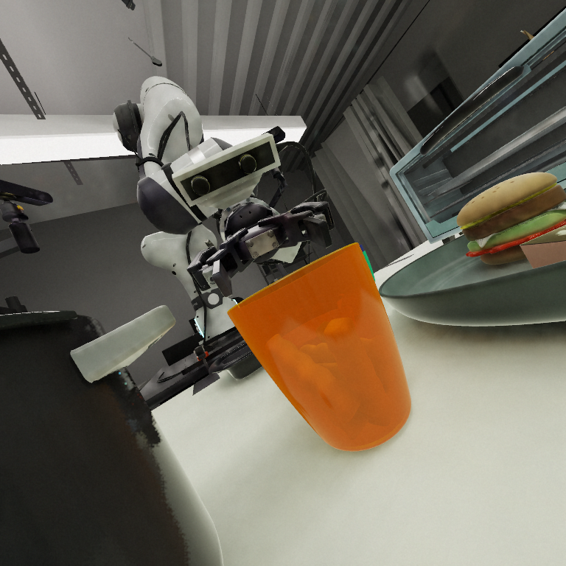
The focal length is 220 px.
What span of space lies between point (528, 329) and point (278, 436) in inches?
5.90

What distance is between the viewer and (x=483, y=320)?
0.106 m

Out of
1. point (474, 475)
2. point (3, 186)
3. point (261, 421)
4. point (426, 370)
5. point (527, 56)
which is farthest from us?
point (3, 186)

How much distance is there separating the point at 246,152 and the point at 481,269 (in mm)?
283

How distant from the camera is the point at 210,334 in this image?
0.684m

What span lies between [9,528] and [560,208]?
0.950ft

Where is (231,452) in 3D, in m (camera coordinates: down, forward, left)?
(0.113, 0.143, 0.034)

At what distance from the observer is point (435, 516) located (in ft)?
0.200

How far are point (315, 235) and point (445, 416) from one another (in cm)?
14.4

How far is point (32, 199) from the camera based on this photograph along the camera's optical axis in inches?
20.54

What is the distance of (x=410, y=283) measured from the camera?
0.248 m

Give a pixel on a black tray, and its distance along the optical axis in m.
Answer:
[232,362], 0.285 m

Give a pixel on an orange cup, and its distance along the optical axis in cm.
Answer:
[343, 399], 8.5 cm

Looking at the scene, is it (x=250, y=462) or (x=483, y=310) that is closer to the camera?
(x=483, y=310)

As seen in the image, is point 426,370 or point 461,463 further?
point 426,370

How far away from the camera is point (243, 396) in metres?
0.233

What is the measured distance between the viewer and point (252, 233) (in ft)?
0.768

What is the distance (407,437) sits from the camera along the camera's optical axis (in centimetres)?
8.9

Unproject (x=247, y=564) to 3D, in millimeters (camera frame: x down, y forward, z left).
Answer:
(96, 74, 12)
